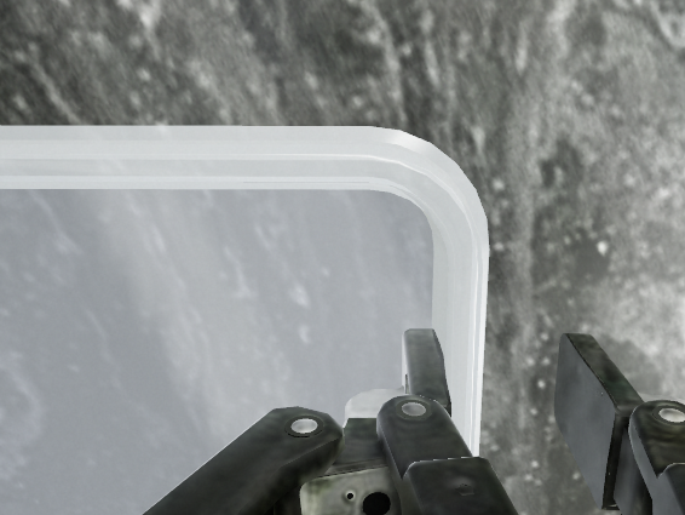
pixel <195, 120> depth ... 0.170 m
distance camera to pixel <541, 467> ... 0.194 m
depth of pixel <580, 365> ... 0.152 m
